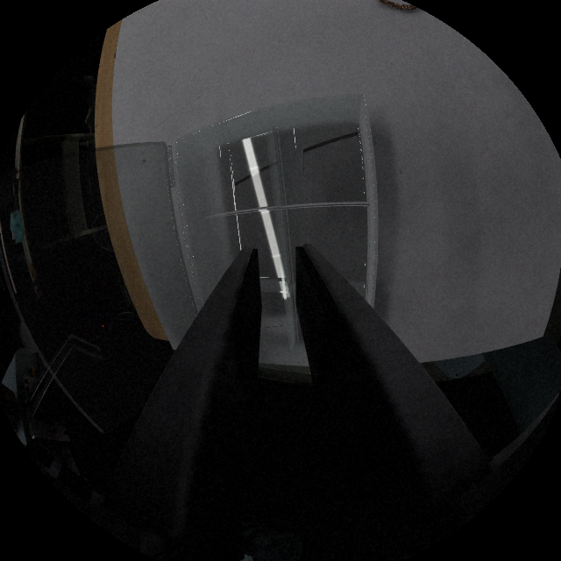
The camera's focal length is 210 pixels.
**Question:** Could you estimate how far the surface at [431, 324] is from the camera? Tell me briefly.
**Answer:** Approximately 14.5 cm.

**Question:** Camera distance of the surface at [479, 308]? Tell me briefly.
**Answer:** About 12.4 cm from the camera.

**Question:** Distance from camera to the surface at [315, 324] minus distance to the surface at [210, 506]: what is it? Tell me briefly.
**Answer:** Estimated 3.8 cm.

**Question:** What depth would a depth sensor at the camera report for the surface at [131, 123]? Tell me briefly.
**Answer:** It's 15.6 cm away.

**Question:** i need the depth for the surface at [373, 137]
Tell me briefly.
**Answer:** 11.1 cm, roughly.

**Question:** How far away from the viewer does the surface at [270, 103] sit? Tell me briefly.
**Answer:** I'd estimate 12.0 cm.

